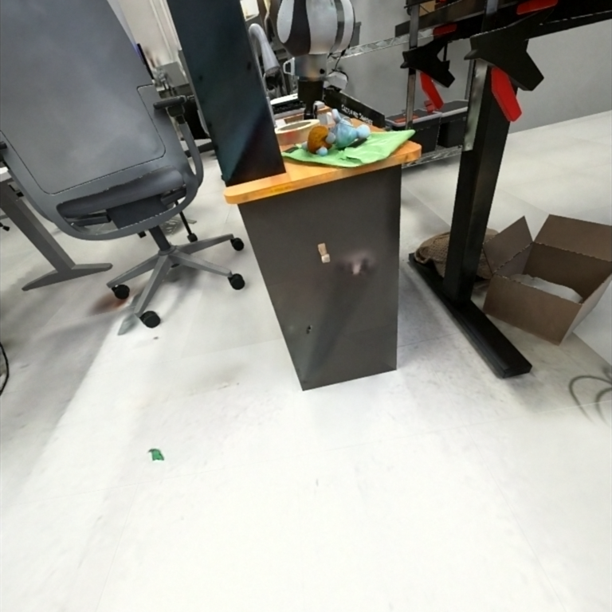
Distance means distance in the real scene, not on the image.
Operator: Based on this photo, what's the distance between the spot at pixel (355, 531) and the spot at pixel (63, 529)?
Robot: 0.669 meters
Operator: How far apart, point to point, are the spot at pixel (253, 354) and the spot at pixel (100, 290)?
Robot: 1.124 meters
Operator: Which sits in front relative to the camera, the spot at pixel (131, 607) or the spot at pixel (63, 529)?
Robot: the spot at pixel (131, 607)
